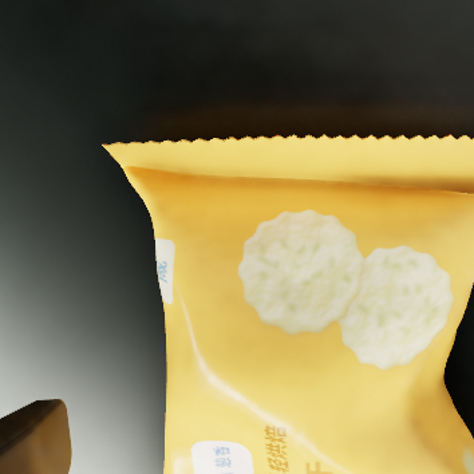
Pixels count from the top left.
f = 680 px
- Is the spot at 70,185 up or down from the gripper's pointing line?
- To aim directly at the spot at 70,185, the end effector must shift, in its own frame, up.
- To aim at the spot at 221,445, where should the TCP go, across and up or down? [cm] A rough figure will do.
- 2 centimeters left and 1 centimeter down should do it.
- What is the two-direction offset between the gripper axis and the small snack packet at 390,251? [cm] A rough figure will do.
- 1 centimeter right and 2 centimeters up to line up with the small snack packet.
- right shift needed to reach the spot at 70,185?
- Nope.
